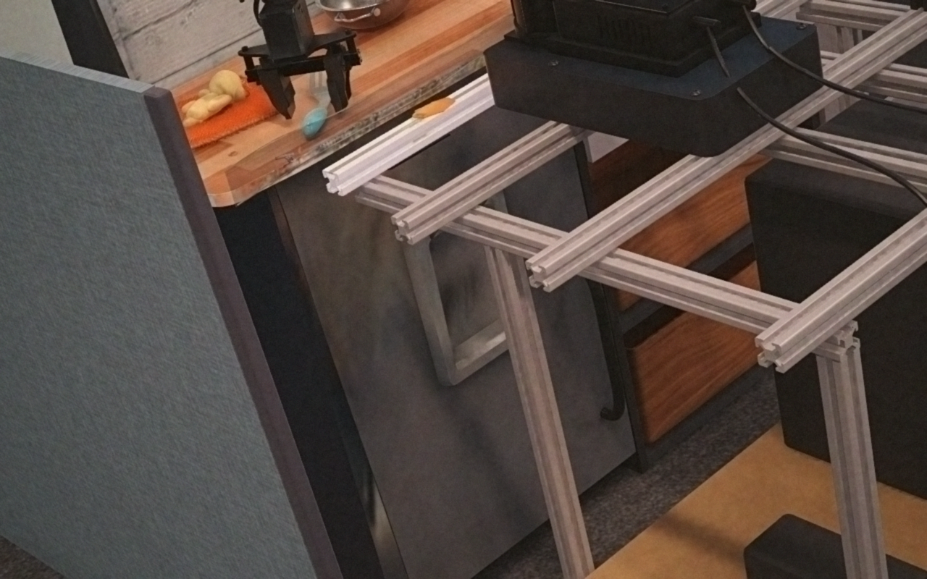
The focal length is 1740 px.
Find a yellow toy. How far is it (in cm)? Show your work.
Position in the image: (210, 101)
Endpoints: (182, 111), (241, 81)
Size in the image = sqrt((241 - 182)^2 + (111 - 81)^2) = 66 px
Physical size ≈ 5.8 cm
Distance = focal length * physical size / size in the image = 1740 * 5.8 / 66 = 152.9 cm
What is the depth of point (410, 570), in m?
1.613
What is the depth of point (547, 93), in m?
1.327
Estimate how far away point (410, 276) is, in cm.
152.4
